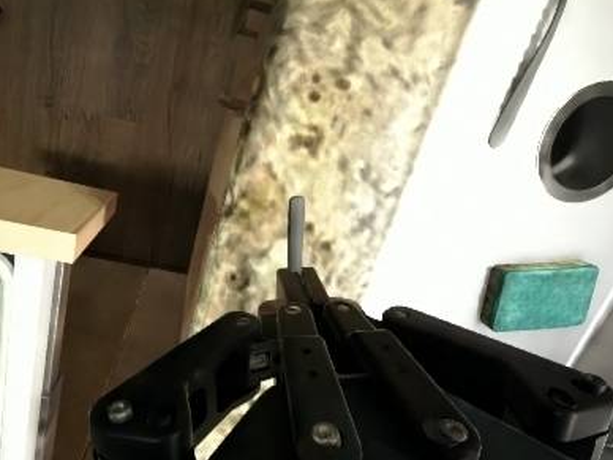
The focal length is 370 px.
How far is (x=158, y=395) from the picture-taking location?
82 mm

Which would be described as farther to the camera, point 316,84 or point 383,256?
point 383,256

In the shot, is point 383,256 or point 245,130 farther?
point 383,256

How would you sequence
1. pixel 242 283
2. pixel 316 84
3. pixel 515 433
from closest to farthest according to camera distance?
pixel 515 433 → pixel 316 84 → pixel 242 283

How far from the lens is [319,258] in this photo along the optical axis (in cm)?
20.3

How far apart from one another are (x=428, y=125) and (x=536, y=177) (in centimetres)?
26.2

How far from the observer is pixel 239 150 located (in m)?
0.18

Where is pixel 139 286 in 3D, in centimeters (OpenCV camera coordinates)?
(-39.8, 13.4, 82.3)

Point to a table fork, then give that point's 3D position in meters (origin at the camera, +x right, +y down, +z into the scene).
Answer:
[514, 103], at (0.178, -0.111, 0.365)

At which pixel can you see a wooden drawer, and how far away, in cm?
(45, 215), 21.1 cm

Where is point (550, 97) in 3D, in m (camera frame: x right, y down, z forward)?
(0.215, -0.119, 0.379)

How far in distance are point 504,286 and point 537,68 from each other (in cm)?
20.2

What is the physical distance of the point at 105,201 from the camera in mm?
273

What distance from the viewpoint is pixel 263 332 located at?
0.395ft

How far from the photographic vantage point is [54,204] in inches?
9.18

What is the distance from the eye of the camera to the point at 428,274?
408mm

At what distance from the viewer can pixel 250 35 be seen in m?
0.47

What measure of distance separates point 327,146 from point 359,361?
11.2 centimetres

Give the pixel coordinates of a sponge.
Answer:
(514, 290)

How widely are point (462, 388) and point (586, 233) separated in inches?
16.07
